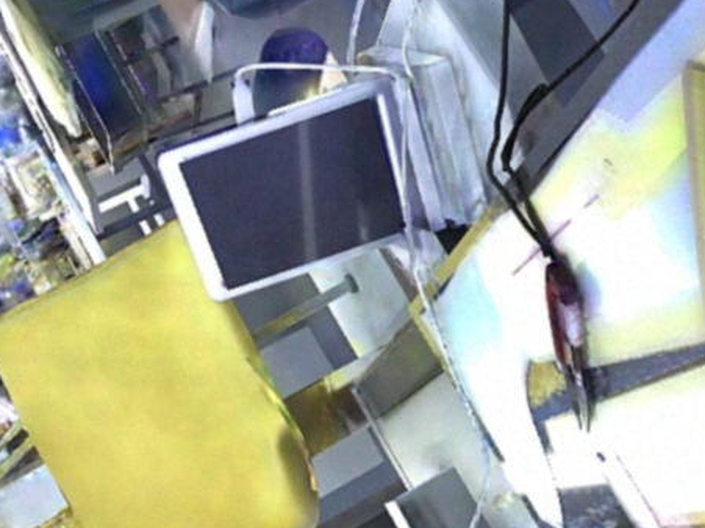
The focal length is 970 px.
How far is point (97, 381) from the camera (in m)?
1.125
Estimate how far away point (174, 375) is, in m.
1.084
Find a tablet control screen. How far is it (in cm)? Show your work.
Position in the image: (346, 180)
Edges: (271, 111), (324, 266)
Apparent size = sqrt((324 - 271)**2 + (266 - 111)**2) = 164 px
Actual size ~ 15.2 cm
Distance from the camera = focal length * actual size / apparent size = 970 * 15.2 / 164 = 89.9 cm
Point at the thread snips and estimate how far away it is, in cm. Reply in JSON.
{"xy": [565, 330], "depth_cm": 53.1}
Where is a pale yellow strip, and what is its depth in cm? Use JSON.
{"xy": [701, 150], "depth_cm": 36.9}
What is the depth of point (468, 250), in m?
0.617
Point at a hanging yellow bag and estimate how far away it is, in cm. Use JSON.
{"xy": [197, 438], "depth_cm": 106.4}
